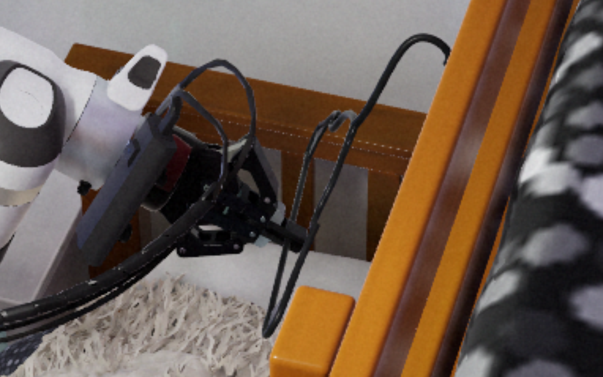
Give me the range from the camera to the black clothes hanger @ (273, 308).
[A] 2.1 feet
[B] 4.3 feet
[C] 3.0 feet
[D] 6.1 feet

D

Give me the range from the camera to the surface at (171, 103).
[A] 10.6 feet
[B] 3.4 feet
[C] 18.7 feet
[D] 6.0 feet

D

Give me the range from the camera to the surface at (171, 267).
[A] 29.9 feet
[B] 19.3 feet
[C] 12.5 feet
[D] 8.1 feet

D

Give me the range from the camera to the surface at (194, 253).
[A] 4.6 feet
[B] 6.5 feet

B

